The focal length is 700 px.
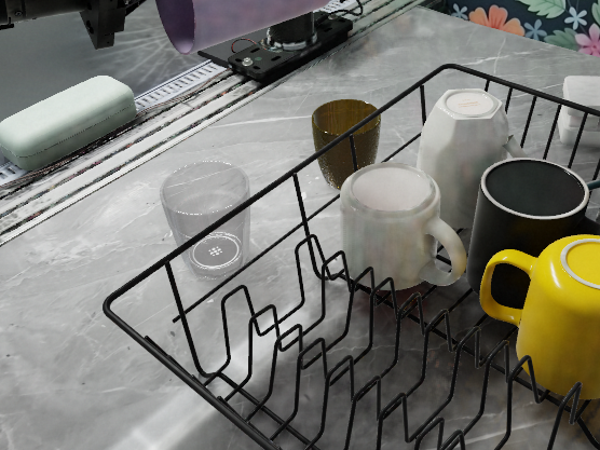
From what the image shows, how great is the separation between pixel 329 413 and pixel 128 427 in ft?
0.526

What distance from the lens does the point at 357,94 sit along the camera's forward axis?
0.930m

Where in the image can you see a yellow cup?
(581, 307)

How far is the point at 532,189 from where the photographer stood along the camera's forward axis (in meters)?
0.555

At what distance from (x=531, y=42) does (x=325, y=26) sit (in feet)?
0.975

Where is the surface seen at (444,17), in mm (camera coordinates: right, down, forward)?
(223, -322, 1093)

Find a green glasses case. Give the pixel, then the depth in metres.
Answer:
(60,112), 0.828 metres

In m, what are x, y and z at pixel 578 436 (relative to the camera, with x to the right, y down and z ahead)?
(0.208, 0.158, 0.530)

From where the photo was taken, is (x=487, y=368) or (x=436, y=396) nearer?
(x=487, y=368)

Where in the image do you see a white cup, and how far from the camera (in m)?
(406, 202), 0.578 m

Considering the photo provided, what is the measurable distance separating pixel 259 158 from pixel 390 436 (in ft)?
1.307

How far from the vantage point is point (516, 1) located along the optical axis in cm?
110.2

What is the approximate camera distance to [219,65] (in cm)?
100.8

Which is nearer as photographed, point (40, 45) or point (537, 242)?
point (537, 242)

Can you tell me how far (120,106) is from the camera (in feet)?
2.848

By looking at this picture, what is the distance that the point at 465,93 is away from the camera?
0.645 meters

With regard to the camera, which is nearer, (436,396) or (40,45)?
(436,396)

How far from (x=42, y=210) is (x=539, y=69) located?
667mm

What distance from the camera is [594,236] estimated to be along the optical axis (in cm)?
51.0

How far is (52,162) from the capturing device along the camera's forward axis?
84.1 cm
